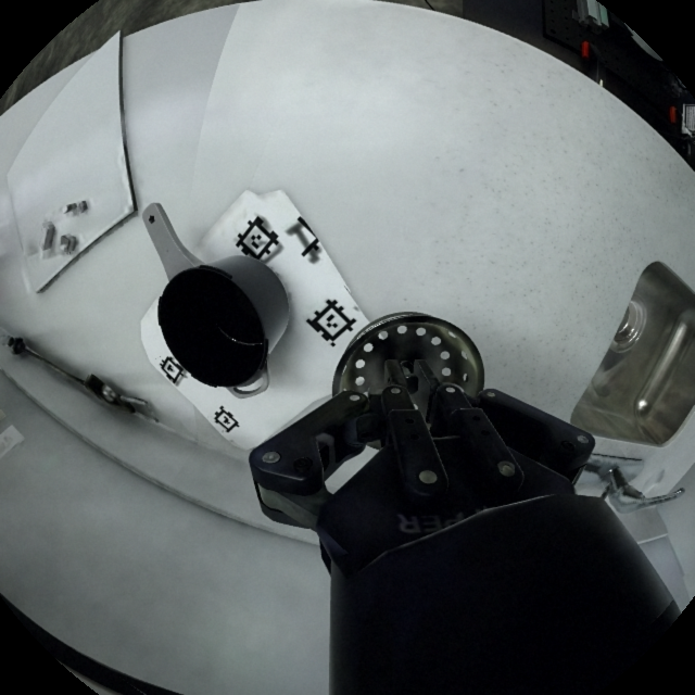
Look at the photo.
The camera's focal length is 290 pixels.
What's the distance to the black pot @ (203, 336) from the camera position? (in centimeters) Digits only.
29.6

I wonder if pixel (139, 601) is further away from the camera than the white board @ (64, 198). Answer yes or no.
No

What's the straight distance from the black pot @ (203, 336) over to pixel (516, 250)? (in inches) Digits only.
13.2

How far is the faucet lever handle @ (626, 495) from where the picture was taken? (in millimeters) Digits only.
269

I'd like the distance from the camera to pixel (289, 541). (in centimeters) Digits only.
33.7

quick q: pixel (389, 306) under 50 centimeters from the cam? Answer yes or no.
Yes

